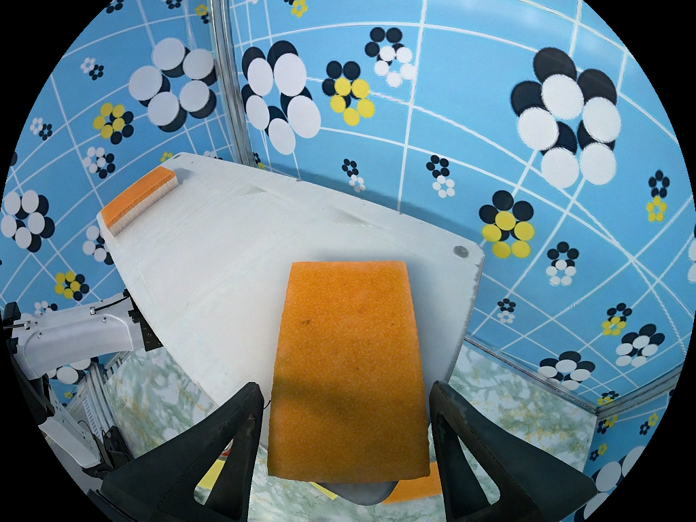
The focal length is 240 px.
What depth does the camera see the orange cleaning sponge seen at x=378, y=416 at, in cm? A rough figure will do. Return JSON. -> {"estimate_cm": 9}
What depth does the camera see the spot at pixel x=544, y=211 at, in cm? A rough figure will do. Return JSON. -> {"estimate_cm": 26}
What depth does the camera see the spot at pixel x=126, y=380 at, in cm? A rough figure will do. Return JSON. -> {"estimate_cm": 37}
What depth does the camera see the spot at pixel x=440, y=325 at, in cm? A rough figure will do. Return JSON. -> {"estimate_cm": 14}
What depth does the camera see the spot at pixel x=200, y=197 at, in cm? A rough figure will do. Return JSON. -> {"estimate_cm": 23}
